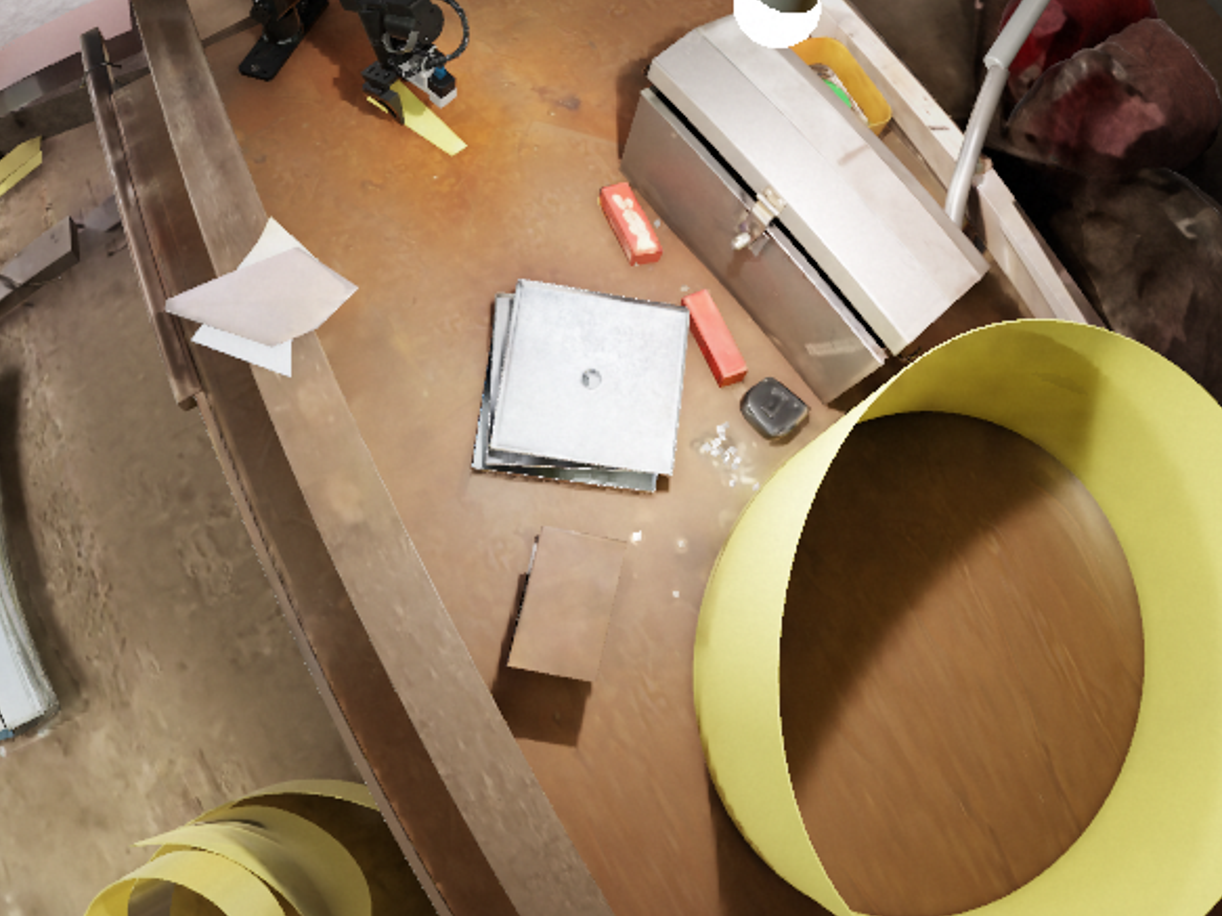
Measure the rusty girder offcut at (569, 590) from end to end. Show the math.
Actual size ~ 16.4 cm
Edge pixels: (551, 674), (582, 532)
Size in pixels = sqrt((582 - 551)**2 + (674 - 532)**2) = 145 px
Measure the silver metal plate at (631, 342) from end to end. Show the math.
Actual size ~ 23.2 cm
Edge pixels: (503, 363), (681, 390)
Size in pixels = sqrt((681 - 503)**2 + (390 - 363)**2) = 180 px
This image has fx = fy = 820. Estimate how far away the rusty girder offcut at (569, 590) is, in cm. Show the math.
Distance = focal length * actual size / size in pixels = 820 * 16.4 / 145 = 92.7 cm
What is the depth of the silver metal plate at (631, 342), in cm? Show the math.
Distance = focal length * actual size / size in pixels = 820 * 23.2 / 180 = 105.7 cm
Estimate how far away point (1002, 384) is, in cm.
98.2
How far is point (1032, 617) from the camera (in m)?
1.017
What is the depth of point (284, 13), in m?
1.140
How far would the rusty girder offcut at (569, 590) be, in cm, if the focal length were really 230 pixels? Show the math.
Distance = focal length * actual size / size in pixels = 230 * 16.4 / 145 = 26.0 cm
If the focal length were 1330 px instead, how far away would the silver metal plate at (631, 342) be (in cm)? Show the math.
Distance = focal length * actual size / size in pixels = 1330 * 23.2 / 180 = 171.4 cm
